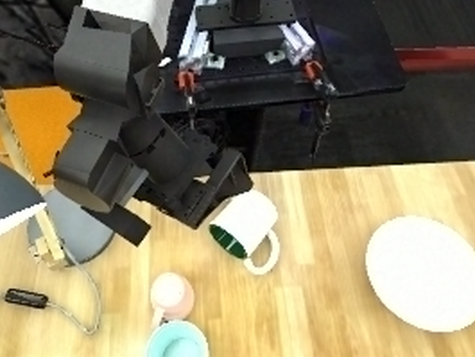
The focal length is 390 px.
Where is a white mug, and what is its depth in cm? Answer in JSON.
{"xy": [242, 223], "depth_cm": 55.6}
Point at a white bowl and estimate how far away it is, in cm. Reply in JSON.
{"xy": [405, 277], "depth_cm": 57.7}
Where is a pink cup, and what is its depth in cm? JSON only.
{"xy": [167, 289], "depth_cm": 52.0}
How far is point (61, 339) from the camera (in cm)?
55.4
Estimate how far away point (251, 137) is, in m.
1.011
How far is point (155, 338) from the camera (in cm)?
48.7
